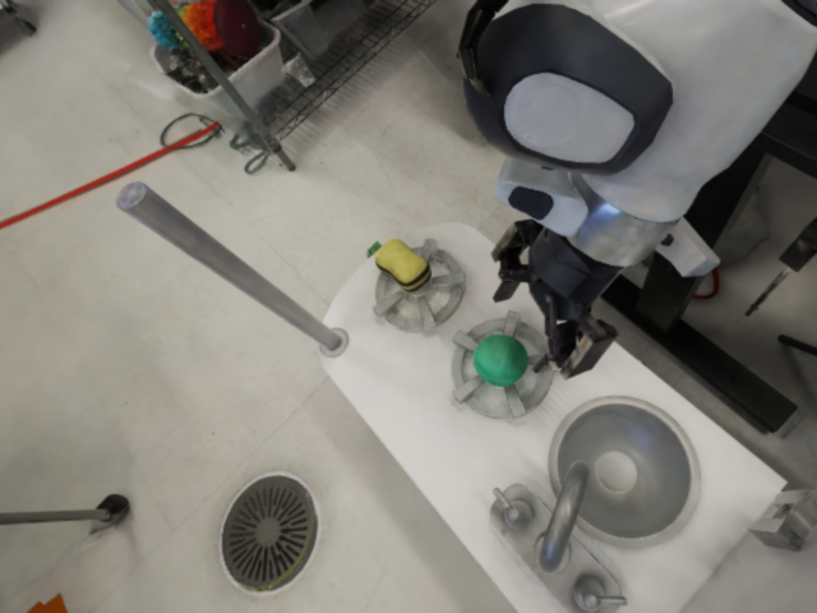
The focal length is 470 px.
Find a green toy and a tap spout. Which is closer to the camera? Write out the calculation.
Green toy: at (499, 369), depth ≈ 53.1 cm
Tap spout: at (580, 479), depth ≈ 39.7 cm
Compare the depths: 39.7 < 53.1
Closer to the camera: tap spout
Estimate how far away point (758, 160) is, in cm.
49.8
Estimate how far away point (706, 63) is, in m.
0.228
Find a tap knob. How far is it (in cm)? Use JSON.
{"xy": [521, 517], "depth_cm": 47.6}
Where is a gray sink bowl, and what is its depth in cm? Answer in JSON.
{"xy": [627, 446], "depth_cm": 59.3}
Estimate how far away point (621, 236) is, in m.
0.317
